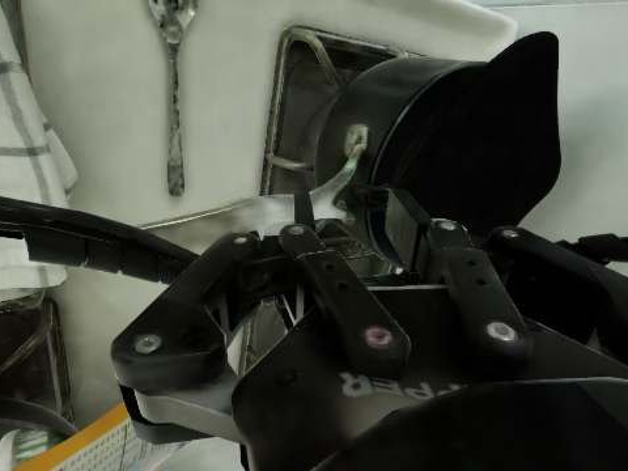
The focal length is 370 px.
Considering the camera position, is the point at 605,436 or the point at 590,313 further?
the point at 590,313

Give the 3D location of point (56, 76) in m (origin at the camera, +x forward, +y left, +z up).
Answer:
(0.228, 0.164, 0.101)

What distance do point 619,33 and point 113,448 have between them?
0.583 metres

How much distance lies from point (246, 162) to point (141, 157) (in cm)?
8.7

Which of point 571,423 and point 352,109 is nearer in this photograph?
point 571,423

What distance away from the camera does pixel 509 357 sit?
7.3cm

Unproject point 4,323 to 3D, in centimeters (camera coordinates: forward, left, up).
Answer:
(29.3, 25.7, -7.3)

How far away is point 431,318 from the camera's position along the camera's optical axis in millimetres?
91

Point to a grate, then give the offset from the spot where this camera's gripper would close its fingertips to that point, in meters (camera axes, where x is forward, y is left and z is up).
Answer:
[46, 317], offset (0.094, 0.216, -0.073)

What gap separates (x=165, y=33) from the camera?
9.67 inches

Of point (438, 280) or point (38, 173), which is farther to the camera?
point (38, 173)

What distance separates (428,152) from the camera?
0.272 m

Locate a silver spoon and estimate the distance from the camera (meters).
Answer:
(183, 11), 0.247 meters

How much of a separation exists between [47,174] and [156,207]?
10.7 cm

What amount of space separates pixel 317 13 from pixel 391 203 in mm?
222

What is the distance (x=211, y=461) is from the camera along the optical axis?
1.509ft

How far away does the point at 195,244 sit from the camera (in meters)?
0.169

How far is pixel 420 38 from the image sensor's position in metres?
0.374

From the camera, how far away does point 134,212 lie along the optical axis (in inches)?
11.42
